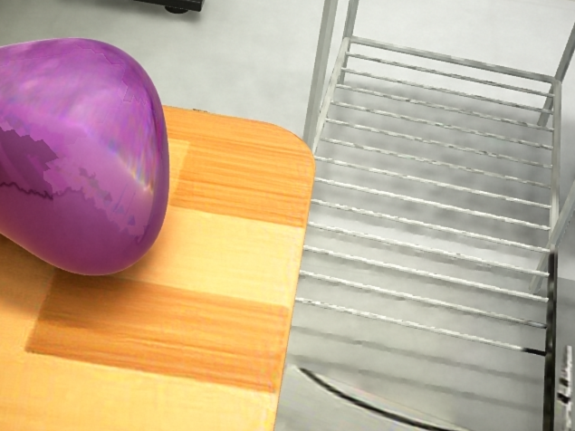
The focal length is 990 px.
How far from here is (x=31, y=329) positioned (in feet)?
0.839

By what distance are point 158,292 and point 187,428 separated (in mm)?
44

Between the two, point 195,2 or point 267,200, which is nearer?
point 267,200

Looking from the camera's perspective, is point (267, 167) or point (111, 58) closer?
point (111, 58)

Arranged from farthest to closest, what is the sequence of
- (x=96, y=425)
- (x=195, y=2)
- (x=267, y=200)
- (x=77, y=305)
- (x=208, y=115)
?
1. (x=195, y=2)
2. (x=208, y=115)
3. (x=267, y=200)
4. (x=77, y=305)
5. (x=96, y=425)

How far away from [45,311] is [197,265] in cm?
4.4

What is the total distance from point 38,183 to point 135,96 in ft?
0.110

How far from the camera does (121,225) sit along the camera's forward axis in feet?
0.818

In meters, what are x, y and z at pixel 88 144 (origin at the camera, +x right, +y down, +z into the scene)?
(-0.049, -0.018, 0.243)

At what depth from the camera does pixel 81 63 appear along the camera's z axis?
251 millimetres

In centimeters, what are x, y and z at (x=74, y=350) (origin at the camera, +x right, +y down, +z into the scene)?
(-5.4, 3.5, 25.2)

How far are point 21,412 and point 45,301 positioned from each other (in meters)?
0.035

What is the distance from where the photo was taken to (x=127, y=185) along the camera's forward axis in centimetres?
24.8

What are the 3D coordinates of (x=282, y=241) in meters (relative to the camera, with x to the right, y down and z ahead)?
(-0.002, 0.008, 0.288)

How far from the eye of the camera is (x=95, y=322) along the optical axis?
259 mm

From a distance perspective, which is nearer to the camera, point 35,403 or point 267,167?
point 35,403

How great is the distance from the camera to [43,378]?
24.5cm

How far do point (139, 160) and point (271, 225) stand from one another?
55 mm

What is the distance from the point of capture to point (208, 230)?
28.8 cm

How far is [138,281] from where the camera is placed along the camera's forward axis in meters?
0.271

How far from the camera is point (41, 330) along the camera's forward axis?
0.839 ft

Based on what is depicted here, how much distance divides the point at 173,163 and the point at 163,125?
42 millimetres

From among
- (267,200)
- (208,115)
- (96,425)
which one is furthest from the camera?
(208,115)
